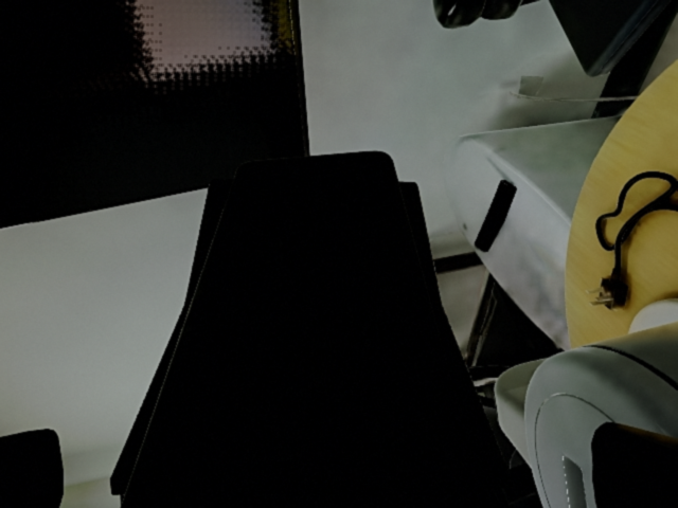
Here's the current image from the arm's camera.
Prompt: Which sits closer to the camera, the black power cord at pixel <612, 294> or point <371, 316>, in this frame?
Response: point <371, 316>

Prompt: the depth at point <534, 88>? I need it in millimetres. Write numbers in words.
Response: one thousand one hundred seventy-eight millimetres

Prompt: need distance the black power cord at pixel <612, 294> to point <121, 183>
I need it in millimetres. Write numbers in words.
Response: eight hundred seven millimetres

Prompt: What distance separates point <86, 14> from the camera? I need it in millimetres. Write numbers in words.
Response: four hundred eighty-three millimetres

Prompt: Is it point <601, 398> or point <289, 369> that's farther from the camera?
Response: point <601, 398>

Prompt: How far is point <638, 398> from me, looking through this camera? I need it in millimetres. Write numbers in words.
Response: one hundred fifty-one millimetres

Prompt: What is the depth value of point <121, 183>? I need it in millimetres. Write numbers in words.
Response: eight hundred forty millimetres

